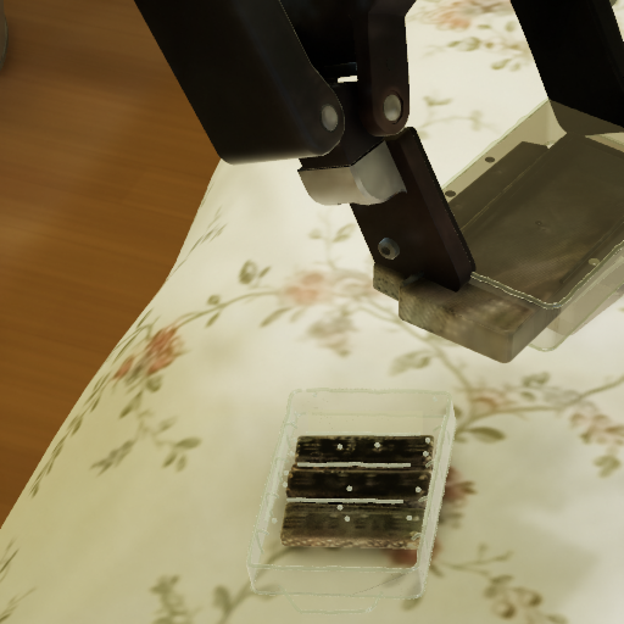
Point [205, 344] is how far from the camera? (in inches)
=> roughly 27.6 inches
Which sits in front relative to the camera, point [287, 494] or point [302, 62]?
=> point [302, 62]
At what distance from the camera does point [483, 316] appear? (in inches)
=> roughly 19.8 inches
What's the depth of point [174, 59] in this frame? (in inches)
=> roughly 18.9 inches
Could you estimate how far point [287, 306] is from the camera? (in inches)
=> roughly 27.6 inches
